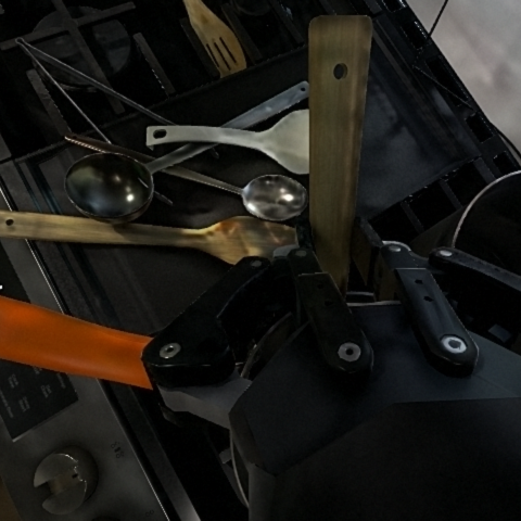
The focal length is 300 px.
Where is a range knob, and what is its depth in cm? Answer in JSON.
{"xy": [71, 468], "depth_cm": 27.3}
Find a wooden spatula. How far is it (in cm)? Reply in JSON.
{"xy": [227, 232], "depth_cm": 31.8}
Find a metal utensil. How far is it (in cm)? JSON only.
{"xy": [114, 178], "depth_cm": 30.8}
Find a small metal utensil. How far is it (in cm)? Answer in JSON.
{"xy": [290, 194], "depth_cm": 33.7}
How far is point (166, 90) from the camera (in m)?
0.344
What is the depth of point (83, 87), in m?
0.363
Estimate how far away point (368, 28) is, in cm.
11.8
